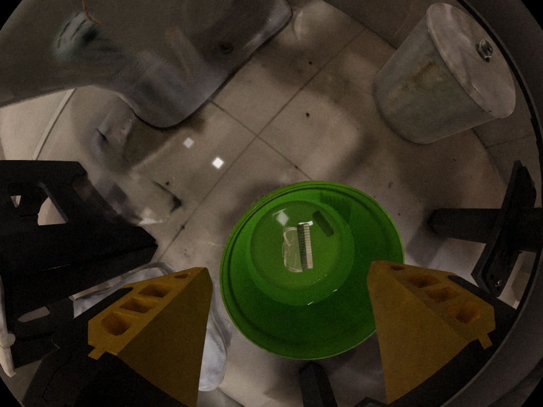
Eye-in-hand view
the waste bin lid located at column 472, row 54 depth value:
6.5 in
depth offset the round waste bin located at column 420, row 104 relative to the spot at pixel column 389, row 258:
2.1 in
direct distance the round waste bin located at column 420, row 104–the spot at pixel column 481, row 97:
4.5 in
